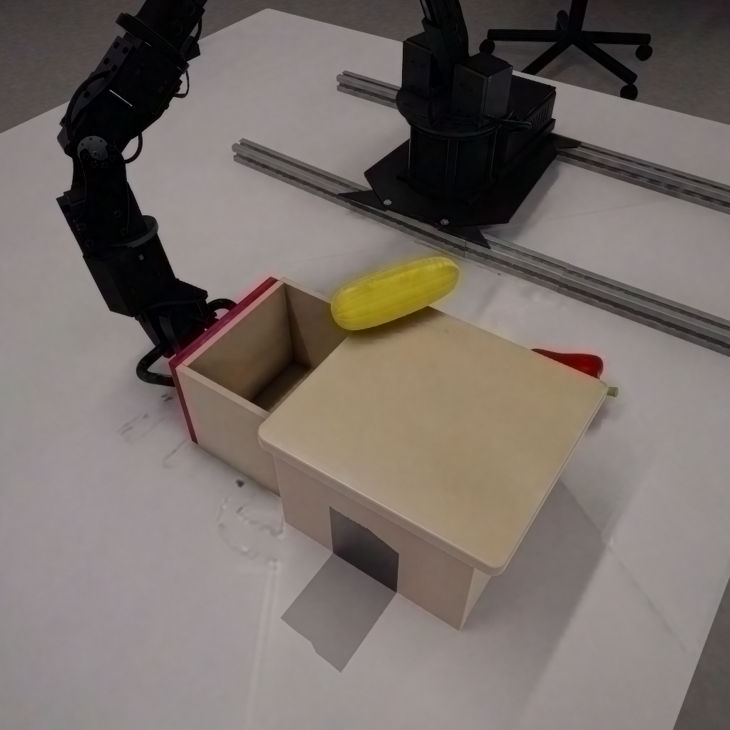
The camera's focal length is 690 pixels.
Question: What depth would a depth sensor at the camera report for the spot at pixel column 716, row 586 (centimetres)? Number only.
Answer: 44.1

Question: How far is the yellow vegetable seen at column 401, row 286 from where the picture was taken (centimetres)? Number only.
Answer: 43.7

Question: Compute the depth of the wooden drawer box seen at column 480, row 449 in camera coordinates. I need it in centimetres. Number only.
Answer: 38.6

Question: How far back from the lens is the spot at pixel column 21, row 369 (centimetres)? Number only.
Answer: 57.4

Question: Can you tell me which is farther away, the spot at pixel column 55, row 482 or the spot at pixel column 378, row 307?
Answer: spot at pixel column 55, row 482

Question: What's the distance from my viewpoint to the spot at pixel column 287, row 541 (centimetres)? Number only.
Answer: 46.5

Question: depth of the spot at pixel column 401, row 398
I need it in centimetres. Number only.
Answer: 41.2

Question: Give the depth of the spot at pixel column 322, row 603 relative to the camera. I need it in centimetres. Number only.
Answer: 43.5

